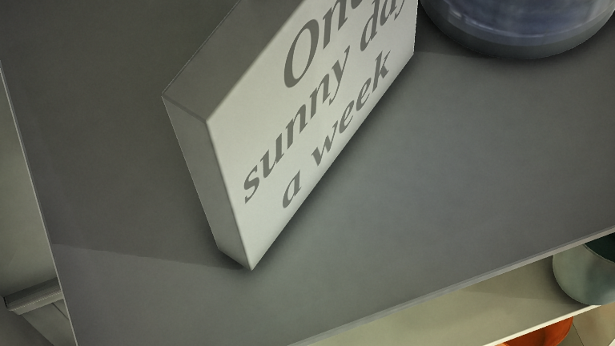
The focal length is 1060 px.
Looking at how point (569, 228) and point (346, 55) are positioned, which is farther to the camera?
point (569, 228)

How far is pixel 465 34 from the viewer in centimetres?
52.7

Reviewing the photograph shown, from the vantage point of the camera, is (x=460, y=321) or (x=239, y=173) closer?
(x=239, y=173)

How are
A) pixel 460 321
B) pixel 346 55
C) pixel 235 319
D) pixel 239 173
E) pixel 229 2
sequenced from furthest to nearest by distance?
pixel 460 321, pixel 229 2, pixel 235 319, pixel 346 55, pixel 239 173

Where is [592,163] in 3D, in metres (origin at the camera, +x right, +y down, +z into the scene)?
(0.137, -0.004, 0.511)

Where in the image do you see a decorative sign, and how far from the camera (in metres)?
[237, 145], 0.389 metres

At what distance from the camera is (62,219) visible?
1.681 ft

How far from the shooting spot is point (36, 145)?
0.53 metres

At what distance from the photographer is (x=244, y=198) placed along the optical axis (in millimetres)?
429

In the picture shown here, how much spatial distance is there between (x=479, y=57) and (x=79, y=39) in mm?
206

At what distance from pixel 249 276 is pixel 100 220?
0.08 metres

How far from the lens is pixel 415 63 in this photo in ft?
1.76

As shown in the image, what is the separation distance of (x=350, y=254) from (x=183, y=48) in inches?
5.55

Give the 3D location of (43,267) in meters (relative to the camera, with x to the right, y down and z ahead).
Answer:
(-0.290, 0.104, 1.169)

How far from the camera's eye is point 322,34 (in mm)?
404

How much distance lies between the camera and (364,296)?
490 millimetres

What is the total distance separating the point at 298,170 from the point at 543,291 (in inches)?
13.55

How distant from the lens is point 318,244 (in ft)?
1.64
